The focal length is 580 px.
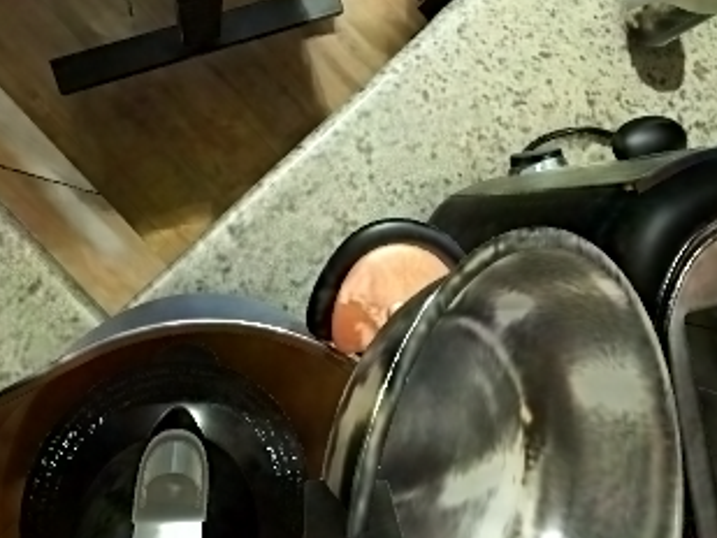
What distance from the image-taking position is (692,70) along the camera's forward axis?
451 millimetres

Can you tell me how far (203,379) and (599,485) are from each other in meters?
0.215

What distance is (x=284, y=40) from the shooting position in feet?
4.097

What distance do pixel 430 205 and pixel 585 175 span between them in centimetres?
14.0

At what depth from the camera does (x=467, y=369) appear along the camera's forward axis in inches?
6.42

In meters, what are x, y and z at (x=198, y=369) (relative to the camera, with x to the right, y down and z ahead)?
(-0.090, 0.051, 0.330)

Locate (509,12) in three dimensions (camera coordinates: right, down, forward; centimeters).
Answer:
(11.1, -19.2, 40.8)

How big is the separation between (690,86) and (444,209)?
0.784 feet

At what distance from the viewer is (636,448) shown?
0.576 ft

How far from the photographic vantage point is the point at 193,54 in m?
1.121

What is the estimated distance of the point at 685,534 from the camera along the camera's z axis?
23.1 centimetres

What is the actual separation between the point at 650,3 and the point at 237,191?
0.976m

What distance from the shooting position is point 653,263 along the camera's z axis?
224 millimetres

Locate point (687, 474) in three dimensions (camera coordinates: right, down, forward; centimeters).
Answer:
(11.3, 6.7, 23.1)

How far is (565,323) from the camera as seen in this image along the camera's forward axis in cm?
17.0

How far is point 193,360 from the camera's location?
0.329 m
